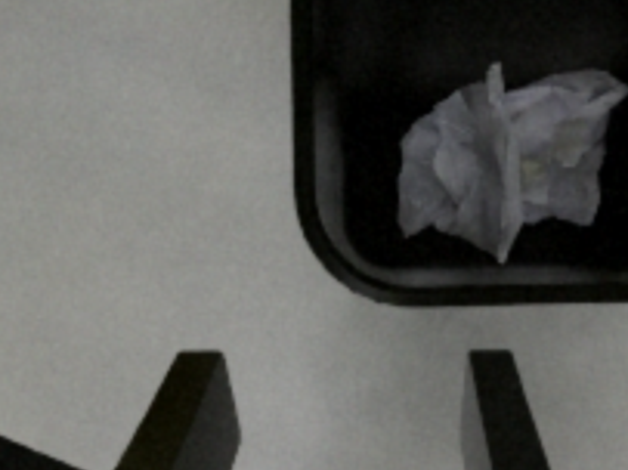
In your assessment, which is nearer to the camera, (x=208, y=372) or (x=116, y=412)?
(x=208, y=372)

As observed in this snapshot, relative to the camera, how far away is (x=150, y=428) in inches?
2.83

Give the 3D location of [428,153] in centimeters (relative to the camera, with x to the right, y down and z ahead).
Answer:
(6.4, -4.1, 28.1)

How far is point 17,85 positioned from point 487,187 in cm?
28.1

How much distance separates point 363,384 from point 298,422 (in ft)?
0.149

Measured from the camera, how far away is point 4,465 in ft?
3.938

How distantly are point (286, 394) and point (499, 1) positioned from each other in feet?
0.761

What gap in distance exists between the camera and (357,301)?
317 mm

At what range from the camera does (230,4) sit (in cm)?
34.7

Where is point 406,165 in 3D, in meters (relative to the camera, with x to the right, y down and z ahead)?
(0.055, -0.036, 0.295)

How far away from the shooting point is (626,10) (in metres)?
0.211

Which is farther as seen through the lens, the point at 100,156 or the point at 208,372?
the point at 100,156

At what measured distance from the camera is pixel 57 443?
12.77 inches

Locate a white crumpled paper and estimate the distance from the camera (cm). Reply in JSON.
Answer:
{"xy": [468, 202], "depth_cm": 26.8}

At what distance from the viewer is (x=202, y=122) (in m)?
0.340

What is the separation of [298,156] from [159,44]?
0.223 metres

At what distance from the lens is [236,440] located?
3.66 inches
